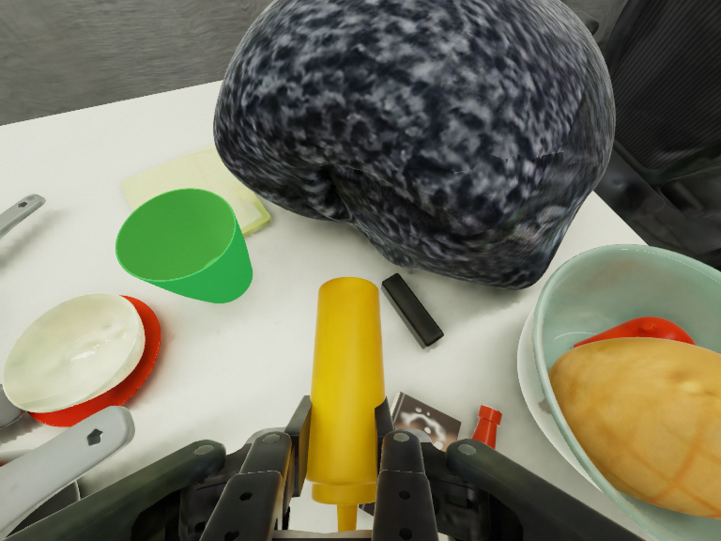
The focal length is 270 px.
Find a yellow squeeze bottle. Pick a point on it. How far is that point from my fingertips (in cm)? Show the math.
Where the fingertips would meet: pixel (345, 416), depth ≈ 12.9 cm
Yellow squeeze bottle: pixel (336, 425), depth ≈ 10.7 cm
Forward = object depth - fingertip depth = 10.7 - 12.9 = -2.2 cm
Right of the fingertips ≈ -0.2 cm
Down from the fingertips ≈ -0.9 cm
Straight-line distance = √(forward² + right² + down²) = √((-2.2)² + (-0.2)² + (-0.9)²) = 2.4 cm
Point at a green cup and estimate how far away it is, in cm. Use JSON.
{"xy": [192, 255], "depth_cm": 24.6}
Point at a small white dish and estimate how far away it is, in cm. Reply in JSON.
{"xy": [79, 364], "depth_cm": 21.1}
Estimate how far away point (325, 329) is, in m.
0.13
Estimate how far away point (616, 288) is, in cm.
21.1
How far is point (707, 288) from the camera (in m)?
0.18
